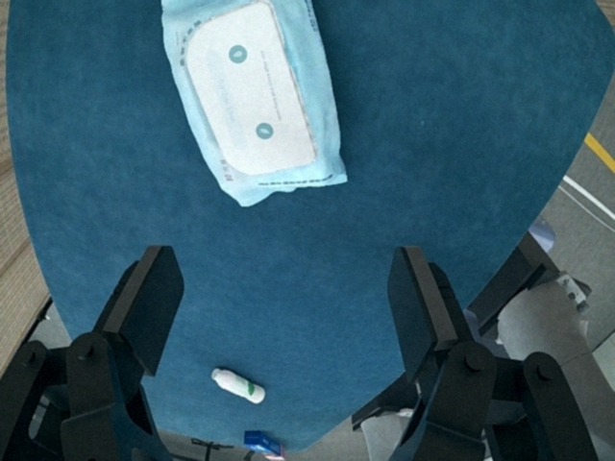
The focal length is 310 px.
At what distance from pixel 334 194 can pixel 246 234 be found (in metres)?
0.11

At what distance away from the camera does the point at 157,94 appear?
0.25 metres

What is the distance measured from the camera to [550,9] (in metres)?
0.18

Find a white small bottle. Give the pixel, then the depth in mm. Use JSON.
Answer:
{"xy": [255, 391], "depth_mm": 548}

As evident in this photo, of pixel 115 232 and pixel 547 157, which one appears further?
pixel 115 232

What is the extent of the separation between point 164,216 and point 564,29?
1.642 ft

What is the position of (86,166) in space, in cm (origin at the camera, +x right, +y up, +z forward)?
(-26.2, 7.6, 29.4)

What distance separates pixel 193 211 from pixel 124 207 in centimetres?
9.4

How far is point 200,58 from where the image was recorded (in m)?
0.17

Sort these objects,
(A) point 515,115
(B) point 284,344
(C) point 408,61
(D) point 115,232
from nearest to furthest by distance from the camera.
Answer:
1. (C) point 408,61
2. (A) point 515,115
3. (D) point 115,232
4. (B) point 284,344

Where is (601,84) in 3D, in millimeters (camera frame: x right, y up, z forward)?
(352, 175, 218)

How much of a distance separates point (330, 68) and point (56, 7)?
30.2 centimetres

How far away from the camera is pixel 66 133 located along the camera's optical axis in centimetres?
26.8

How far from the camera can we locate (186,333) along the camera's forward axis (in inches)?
18.61

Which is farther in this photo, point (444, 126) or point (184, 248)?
point (184, 248)

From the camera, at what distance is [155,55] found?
0.755 feet

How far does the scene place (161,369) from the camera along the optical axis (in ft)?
1.84

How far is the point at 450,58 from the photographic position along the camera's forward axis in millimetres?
231
